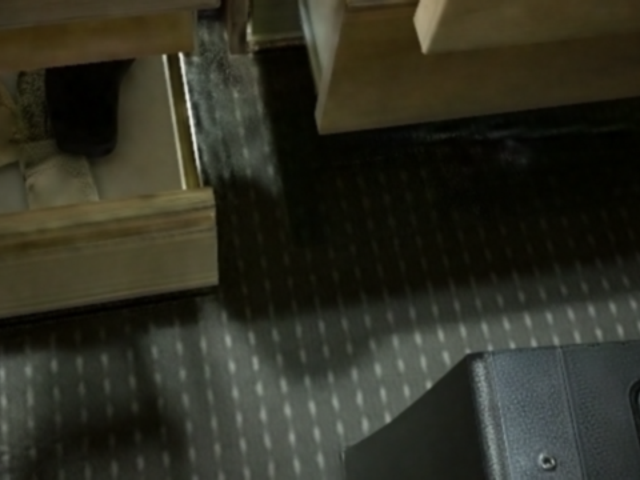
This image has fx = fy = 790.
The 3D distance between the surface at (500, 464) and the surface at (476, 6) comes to 20 centimeters.
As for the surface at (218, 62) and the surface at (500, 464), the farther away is the surface at (218, 62).
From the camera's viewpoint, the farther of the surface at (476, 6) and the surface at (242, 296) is the surface at (242, 296).
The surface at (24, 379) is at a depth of 80 centimeters.
